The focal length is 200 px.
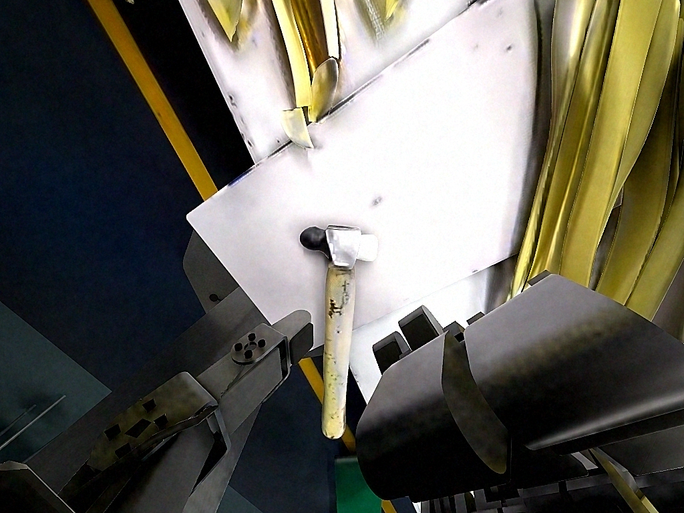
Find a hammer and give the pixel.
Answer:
(336,284)

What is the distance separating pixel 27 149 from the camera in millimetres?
943

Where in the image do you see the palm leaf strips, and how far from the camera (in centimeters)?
(594, 186), 14.7 centimeters

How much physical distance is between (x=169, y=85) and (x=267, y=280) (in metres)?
1.169

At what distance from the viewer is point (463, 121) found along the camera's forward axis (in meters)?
0.167

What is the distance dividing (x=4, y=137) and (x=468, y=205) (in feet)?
6.280

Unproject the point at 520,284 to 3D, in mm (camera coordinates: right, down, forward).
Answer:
(183, 28, 205)

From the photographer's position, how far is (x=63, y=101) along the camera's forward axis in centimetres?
87.7

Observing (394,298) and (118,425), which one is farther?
(394,298)

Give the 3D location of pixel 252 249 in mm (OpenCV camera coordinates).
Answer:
(-93, -7, 208)

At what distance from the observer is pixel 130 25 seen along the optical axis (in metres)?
0.789

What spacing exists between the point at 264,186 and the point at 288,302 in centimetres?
12.4

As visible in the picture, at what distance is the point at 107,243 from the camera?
1067mm

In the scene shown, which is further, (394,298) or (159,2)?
(159,2)

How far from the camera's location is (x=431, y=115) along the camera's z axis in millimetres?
167

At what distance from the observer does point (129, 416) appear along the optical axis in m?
0.074

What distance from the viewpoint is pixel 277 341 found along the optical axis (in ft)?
0.369

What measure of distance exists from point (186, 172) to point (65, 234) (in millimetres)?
797

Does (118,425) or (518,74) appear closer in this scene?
(118,425)
